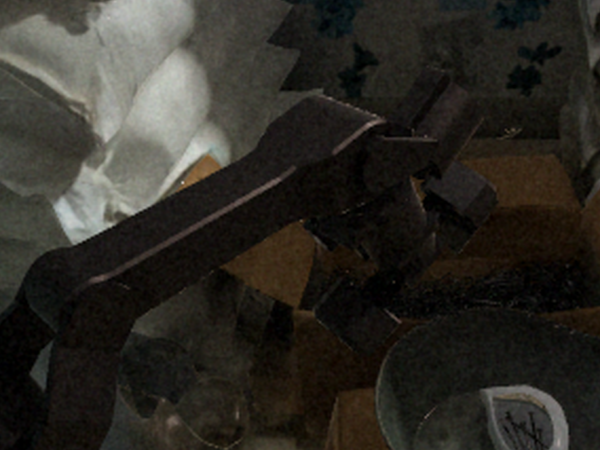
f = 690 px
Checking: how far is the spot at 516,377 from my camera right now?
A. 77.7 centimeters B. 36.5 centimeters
A
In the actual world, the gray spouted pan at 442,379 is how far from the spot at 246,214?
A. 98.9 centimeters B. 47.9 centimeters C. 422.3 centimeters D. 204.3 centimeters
B
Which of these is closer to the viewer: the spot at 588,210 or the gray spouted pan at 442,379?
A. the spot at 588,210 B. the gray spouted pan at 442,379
B
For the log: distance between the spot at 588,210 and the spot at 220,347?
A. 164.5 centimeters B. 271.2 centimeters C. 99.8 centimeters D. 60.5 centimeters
D
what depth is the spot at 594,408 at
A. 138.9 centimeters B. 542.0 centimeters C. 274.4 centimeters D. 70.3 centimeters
D
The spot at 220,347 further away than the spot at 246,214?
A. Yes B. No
A
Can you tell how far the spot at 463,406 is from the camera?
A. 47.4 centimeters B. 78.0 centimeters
B
